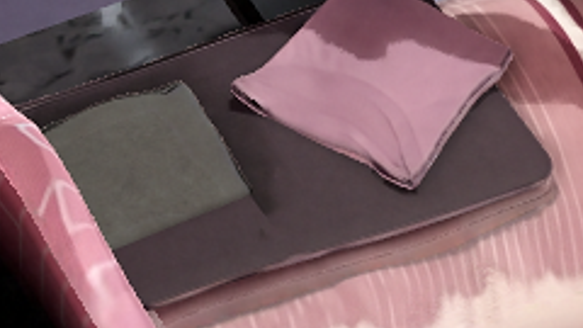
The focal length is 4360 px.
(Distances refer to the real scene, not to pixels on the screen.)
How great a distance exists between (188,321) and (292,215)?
164 mm

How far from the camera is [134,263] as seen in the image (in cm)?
430.2

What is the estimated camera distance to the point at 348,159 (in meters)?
4.42

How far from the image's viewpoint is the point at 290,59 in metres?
4.50

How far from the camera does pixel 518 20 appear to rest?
4574 mm

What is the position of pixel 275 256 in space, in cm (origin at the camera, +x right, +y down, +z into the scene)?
(-1.6, 9.1, 432.2)

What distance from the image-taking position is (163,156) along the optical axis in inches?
173.05

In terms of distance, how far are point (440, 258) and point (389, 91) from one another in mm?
199

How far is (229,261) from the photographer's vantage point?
4.31 m

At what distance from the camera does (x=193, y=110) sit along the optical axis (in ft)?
14.55

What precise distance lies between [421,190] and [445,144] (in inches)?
2.80

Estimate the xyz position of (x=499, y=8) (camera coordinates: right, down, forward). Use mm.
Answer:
(218, -163, 4588)

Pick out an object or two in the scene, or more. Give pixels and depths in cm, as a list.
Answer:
- dark rectangular slab [321,212]: 436.8 cm

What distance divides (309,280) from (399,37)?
32.7 cm

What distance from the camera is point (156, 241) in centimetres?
432.4
